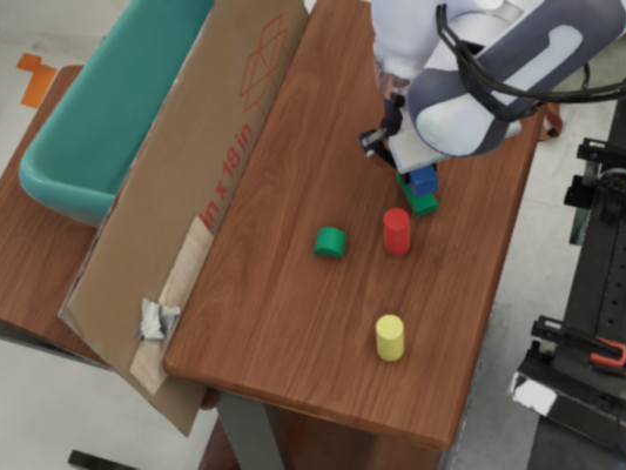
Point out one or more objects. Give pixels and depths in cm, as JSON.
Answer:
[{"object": "green half round block", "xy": [328, 247], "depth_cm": 132.8}, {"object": "yellow round rod", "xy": [390, 340], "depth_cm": 121.6}, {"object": "red round rod", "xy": [395, 239], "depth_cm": 130.2}]

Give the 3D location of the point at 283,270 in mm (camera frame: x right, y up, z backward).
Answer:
(-35, -43, -1338)

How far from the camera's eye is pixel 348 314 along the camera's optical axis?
1301mm

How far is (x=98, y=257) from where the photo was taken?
3.950ft

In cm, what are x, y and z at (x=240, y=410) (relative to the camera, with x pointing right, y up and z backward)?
(-9.5, -22.9, -144.0)

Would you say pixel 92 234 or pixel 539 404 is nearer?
pixel 539 404

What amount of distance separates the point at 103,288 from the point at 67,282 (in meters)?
0.32

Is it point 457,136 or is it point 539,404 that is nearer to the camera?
point 457,136

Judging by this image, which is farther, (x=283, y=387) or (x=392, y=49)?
(x=283, y=387)

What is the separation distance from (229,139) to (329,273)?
229 mm

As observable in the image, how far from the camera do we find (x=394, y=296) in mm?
1308

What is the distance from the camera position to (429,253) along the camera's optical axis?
1334 millimetres

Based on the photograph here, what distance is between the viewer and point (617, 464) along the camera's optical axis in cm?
122.3

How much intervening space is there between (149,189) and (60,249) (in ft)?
1.06

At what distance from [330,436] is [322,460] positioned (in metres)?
0.04

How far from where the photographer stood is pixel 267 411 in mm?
1414

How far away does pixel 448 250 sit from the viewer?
133.3 cm

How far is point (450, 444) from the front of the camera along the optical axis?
48.04 inches
